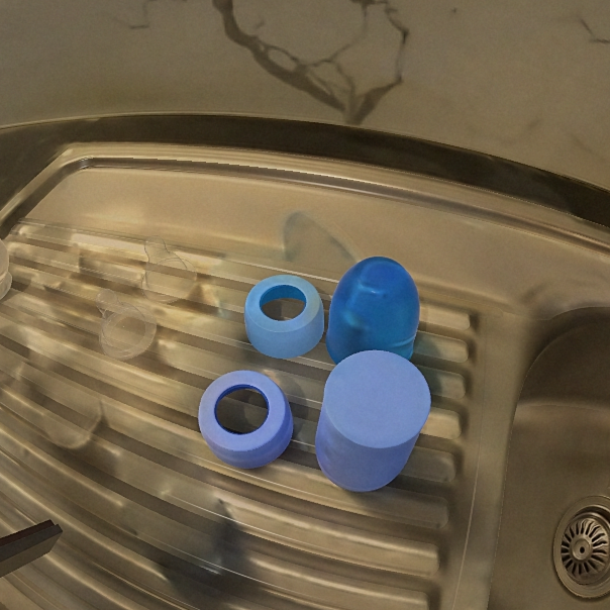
1. What depth would a depth sensor at the camera report for the tall blue cap located at (372, 383)?
The tall blue cap located at (372, 383) sits about 12.9 cm away.
2. Range to the blue ring collar located at (260, 448)?
15.6 cm from the camera.
3. Estimate the distance between the camera and the spot at pixel (229, 482).
16.7 cm, roughly.
4. Camera distance of the clear nipple located at (169, 287)?
It's 23.0 cm away.
